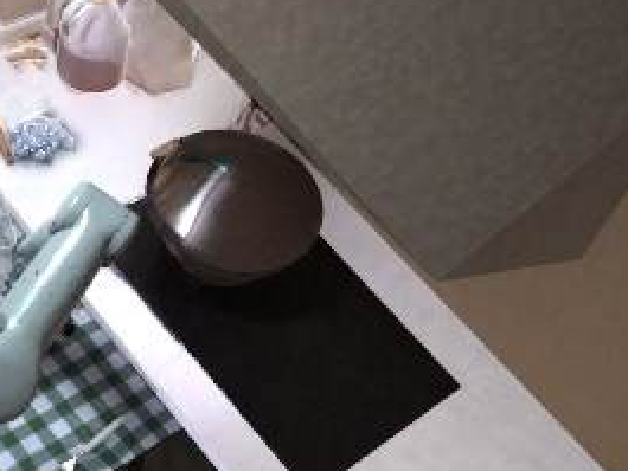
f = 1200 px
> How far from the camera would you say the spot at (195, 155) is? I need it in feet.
7.9 ft or so.
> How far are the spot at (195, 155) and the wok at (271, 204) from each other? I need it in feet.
It's about 0.6 ft.
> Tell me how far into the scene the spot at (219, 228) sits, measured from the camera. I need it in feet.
About 7.6 ft from the camera.
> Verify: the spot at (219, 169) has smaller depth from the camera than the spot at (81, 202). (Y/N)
N
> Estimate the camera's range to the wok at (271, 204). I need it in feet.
It's roughly 7.7 ft from the lens.
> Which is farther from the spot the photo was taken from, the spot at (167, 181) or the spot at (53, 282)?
The spot at (167, 181) is deeper.
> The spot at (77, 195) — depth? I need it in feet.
5.9 ft from the camera.
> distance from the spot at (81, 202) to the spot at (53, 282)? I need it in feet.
Roughly 0.4 ft in a straight line.
